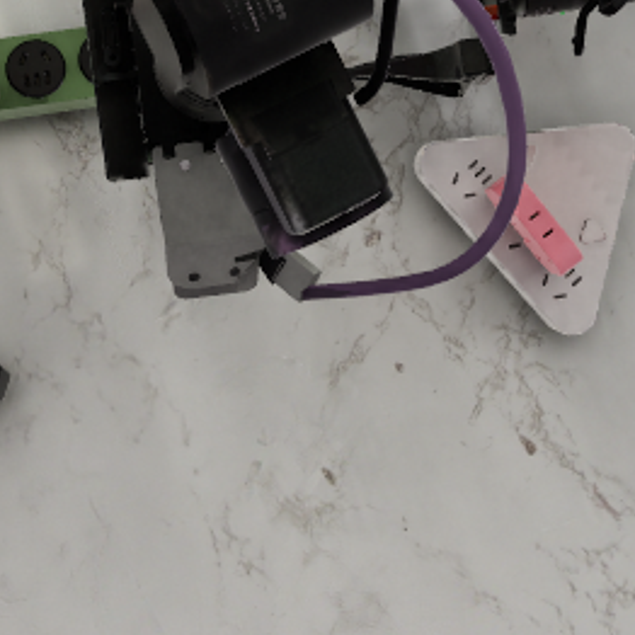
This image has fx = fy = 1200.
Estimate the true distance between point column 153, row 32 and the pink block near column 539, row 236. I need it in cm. 34.1
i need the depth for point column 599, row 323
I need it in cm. 80.1
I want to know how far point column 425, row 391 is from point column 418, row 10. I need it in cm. 25.0
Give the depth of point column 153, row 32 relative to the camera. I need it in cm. 42.1
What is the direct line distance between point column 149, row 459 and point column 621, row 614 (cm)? 31.3
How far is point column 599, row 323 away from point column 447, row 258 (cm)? 10.9
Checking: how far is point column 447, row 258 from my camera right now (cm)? 78.7
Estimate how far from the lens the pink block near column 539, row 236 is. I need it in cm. 70.2
